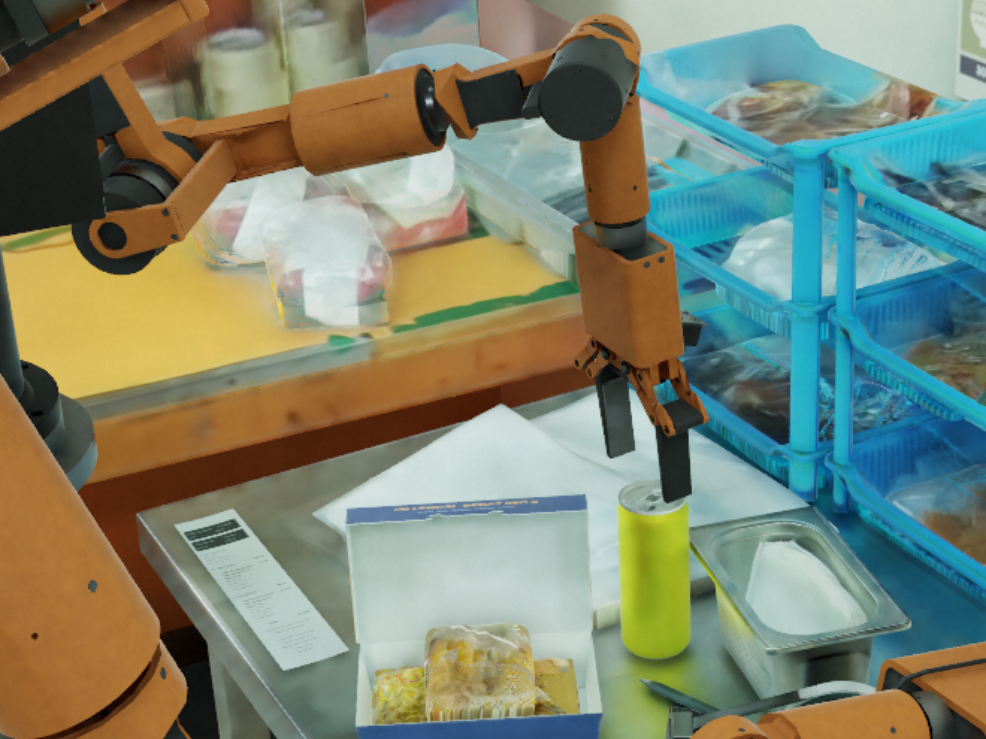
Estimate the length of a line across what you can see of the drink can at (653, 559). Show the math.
Actual size: about 13.6 cm
Edges: (651, 479), (657, 659)
Apparent size = sqrt((657 - 651)^2 + (659 - 479)^2) = 180 px
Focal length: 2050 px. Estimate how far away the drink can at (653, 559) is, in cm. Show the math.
Distance from the camera = focal length * actual size / apparent size = 2050 * 13.6 / 180 = 154.9 cm
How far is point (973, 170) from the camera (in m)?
1.626
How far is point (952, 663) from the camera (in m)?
1.094
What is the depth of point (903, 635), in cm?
155.8
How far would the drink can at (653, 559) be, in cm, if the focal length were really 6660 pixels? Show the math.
Distance from the camera = focal length * actual size / apparent size = 6660 * 13.6 / 180 = 503.2 cm
